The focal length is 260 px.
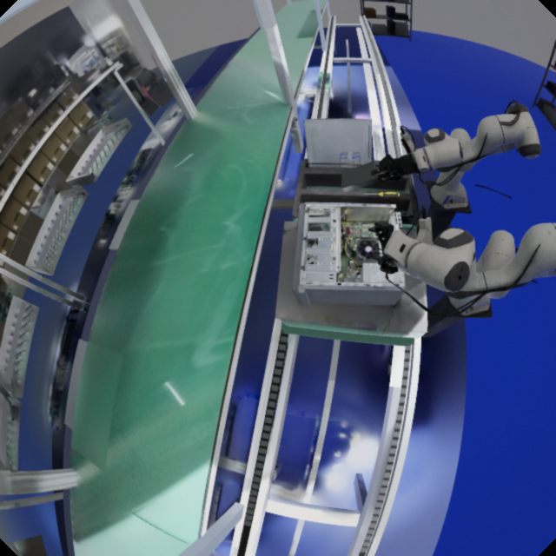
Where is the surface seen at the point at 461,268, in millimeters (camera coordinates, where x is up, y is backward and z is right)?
(20, -445, 375)

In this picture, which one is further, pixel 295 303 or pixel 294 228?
pixel 294 228

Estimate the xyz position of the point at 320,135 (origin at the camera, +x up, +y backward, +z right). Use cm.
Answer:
(70.7, -115.7, 20.9)

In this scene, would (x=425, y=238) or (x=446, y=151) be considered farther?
(x=446, y=151)

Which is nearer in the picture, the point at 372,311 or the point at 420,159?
the point at 420,159

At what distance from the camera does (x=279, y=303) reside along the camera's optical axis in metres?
1.035

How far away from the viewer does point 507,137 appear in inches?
21.80

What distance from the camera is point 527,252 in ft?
1.279

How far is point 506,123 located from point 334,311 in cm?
95.6

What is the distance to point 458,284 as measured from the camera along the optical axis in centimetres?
46.1

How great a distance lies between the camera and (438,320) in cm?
120.5

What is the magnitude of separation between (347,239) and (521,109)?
35.51 inches

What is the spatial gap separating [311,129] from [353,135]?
0.207 m

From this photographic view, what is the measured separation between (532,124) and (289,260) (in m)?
1.155

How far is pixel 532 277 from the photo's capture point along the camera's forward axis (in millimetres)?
402

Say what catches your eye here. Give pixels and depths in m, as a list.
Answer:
- silver-grey hard drive (357,180): 0.927 m
- grey case side panel (356,138): 1.122 m

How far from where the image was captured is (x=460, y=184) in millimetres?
1050

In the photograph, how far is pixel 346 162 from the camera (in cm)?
124.5
